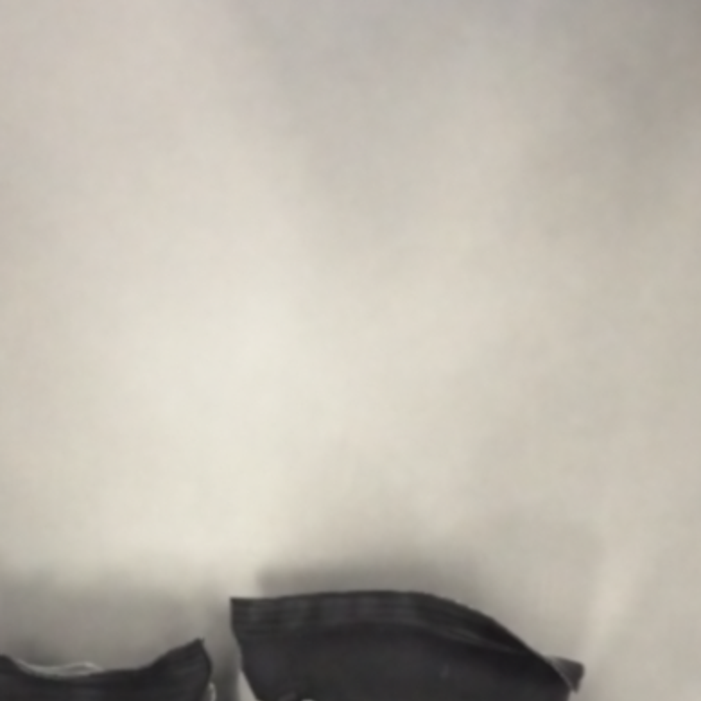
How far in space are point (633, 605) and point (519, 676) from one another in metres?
0.048

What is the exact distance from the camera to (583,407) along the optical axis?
16.0cm

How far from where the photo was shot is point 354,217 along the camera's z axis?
16.2 cm

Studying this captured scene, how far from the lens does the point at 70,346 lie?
0.568 ft

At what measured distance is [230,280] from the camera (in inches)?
6.57

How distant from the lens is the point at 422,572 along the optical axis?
6.64 inches

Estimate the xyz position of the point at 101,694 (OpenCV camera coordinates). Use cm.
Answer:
(-5.8, 8.1, 15.7)

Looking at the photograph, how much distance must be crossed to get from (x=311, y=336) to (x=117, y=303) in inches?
1.91

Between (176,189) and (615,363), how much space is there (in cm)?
11.6

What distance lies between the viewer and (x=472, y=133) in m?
0.157

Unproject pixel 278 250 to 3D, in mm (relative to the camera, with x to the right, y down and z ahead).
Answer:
(-17, -24, 165)

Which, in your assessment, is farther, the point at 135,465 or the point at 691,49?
the point at 135,465

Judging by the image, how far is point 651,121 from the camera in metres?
0.151

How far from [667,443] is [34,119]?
17.4 cm

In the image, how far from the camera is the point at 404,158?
15.9cm

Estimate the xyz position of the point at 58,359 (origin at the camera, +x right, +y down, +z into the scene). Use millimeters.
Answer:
(-73, 3, 174)

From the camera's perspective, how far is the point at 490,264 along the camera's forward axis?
6.26 inches
